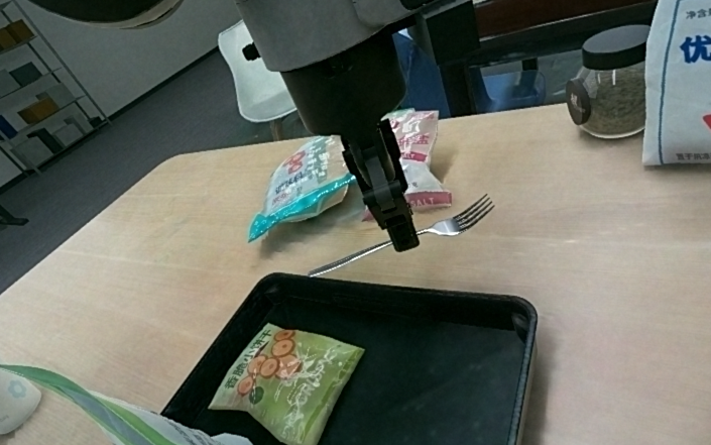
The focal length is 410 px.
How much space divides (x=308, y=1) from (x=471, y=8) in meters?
0.084

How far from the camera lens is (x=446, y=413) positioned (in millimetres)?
290

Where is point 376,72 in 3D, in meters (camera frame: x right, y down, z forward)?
(0.012, -0.089, 0.242)

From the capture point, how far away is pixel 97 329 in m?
0.549

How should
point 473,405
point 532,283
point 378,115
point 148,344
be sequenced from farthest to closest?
1. point 148,344
2. point 532,283
3. point 473,405
4. point 378,115

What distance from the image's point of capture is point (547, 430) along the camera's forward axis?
264mm

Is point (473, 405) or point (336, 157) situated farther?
point (336, 157)

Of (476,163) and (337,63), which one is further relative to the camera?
(476,163)

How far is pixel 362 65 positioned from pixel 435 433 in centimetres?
24.8

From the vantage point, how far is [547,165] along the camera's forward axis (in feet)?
1.541

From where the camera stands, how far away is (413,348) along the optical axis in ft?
1.117

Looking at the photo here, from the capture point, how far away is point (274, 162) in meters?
0.766

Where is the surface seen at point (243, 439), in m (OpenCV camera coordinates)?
(-0.074, 0.143, 0.264)

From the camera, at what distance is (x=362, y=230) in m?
0.503

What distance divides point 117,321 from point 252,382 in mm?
315

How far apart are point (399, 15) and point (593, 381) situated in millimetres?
265

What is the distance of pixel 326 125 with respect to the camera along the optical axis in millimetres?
257
